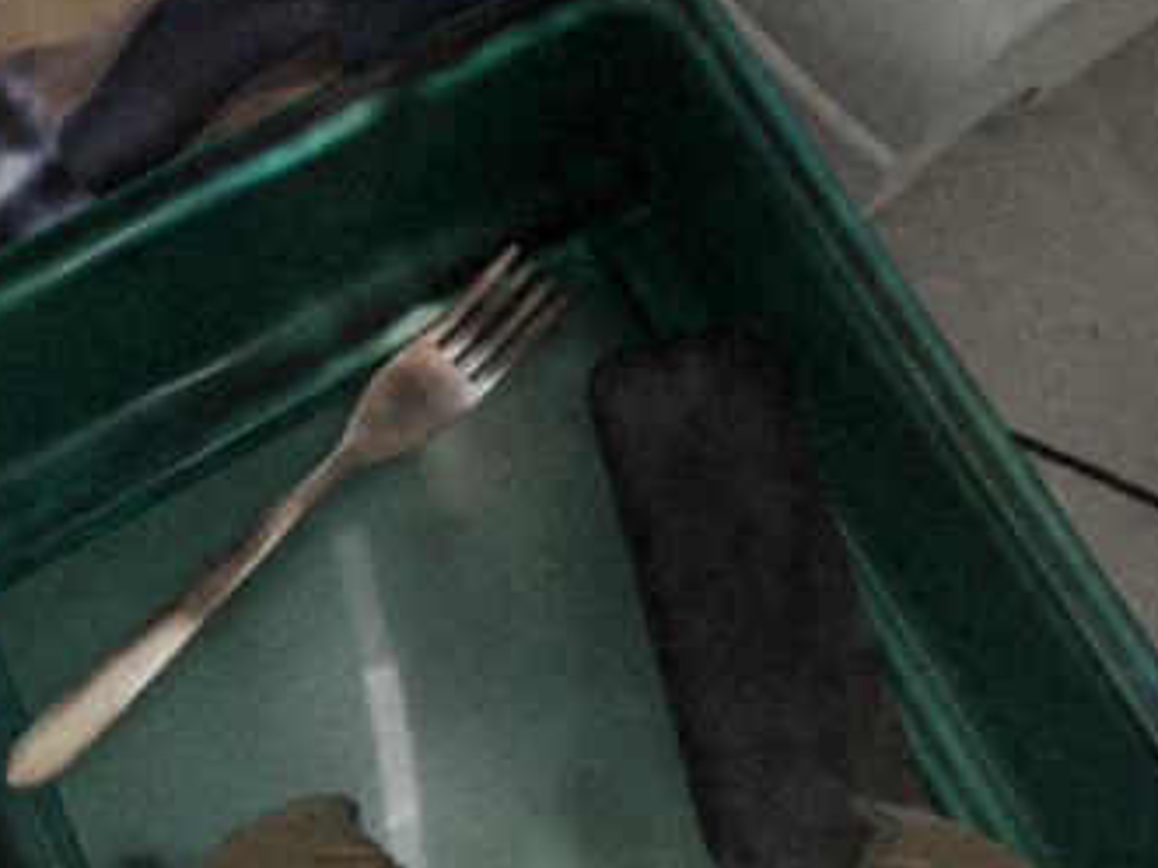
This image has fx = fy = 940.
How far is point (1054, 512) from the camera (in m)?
0.19
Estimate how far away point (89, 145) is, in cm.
22.2
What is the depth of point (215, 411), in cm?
25.5
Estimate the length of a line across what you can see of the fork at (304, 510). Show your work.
Actual size ≈ 15.0 cm
Endpoints: (28, 787), (461, 353)
Apparent size = sqrt((461 - 28)^2 + (787 - 353)^2) = 613 px
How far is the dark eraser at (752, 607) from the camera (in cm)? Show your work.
Actual size ≈ 5.1 cm
Endpoints: (650, 640), (852, 577)
Apparent size = sqrt((852 - 650)^2 + (640 - 577)^2) = 212 px
Distance = focal length * actual size / apparent size = 940 * 5.1 / 212 = 22.6 cm
